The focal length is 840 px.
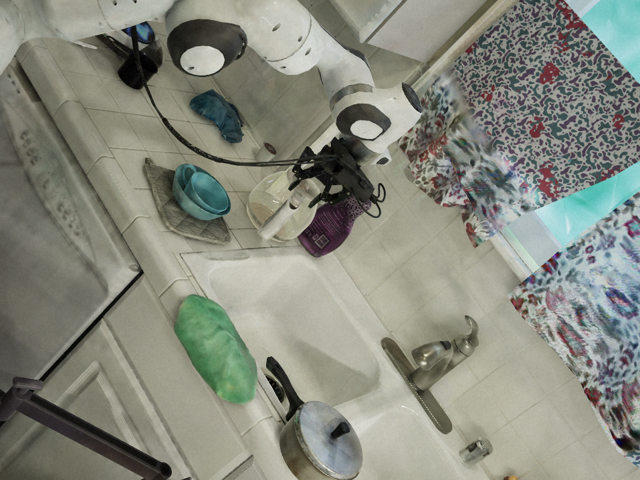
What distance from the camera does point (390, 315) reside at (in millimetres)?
2064

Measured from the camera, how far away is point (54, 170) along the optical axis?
1.76 m

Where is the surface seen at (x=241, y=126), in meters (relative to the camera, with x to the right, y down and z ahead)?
(-0.207, -0.301, 2.232)

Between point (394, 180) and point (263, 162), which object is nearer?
point (263, 162)

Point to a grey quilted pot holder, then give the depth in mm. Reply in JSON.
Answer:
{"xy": [179, 225], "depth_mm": 1710}

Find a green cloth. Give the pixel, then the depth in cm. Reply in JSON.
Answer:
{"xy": [215, 332], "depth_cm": 154.2}

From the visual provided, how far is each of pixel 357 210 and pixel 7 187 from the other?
0.78m

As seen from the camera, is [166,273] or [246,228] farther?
[246,228]

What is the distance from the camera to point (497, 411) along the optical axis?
192.5cm

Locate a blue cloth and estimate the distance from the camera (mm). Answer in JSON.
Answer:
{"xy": [225, 115], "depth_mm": 2153}

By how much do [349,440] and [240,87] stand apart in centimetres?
112.1

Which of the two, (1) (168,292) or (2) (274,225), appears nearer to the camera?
(1) (168,292)

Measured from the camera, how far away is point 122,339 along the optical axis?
1.69 metres

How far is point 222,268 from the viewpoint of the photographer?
1764 millimetres

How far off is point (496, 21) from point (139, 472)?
126.1cm

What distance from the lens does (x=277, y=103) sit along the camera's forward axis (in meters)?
2.22

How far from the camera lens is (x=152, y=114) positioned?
6.423ft

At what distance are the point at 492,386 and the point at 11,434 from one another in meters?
1.09

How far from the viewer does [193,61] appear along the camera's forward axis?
129.5 cm

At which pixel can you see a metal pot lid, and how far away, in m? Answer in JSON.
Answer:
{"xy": [342, 444], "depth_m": 1.499}

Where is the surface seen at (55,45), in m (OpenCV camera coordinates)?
(-0.584, -0.430, 1.859)
